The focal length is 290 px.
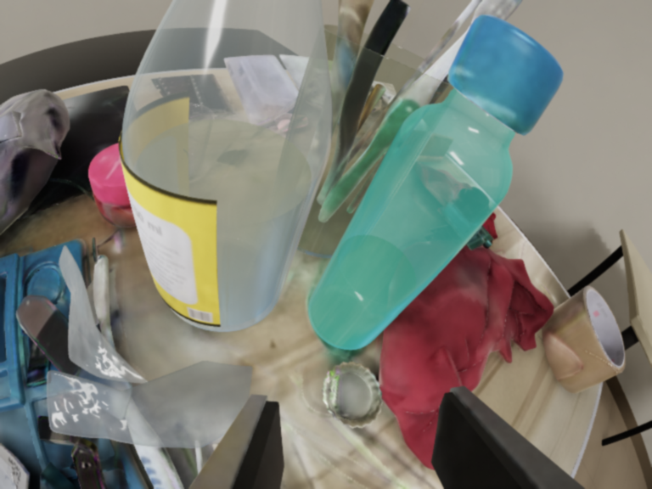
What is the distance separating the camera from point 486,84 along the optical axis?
0.165 feet

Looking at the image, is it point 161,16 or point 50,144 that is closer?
point 50,144

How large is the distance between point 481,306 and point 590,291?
15.1cm

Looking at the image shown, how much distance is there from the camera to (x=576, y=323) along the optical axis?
0.16m

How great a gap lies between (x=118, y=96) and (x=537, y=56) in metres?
0.34

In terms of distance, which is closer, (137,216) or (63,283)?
(137,216)

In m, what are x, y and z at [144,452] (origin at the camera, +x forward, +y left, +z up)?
(0.072, 0.068, -0.078)

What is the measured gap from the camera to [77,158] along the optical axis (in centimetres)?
15.4

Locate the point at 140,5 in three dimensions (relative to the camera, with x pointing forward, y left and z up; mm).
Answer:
(904, 991, 1277)

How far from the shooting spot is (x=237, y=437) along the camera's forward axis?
0.04 m

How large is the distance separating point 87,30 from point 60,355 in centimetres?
181.1

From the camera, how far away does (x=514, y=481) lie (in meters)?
0.03

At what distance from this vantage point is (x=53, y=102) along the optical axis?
0.10 m

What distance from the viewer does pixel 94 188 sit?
117 mm

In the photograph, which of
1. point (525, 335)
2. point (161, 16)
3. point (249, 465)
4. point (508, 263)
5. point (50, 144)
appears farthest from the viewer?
point (161, 16)

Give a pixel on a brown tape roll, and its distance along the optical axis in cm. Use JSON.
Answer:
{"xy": [578, 325], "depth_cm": 15.7}

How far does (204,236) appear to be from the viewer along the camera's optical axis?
0.227ft

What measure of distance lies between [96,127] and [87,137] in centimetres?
1.6

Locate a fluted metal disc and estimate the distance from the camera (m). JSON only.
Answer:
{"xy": [346, 401], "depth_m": 0.121}

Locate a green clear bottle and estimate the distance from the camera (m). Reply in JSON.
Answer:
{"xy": [420, 200], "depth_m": 0.074}
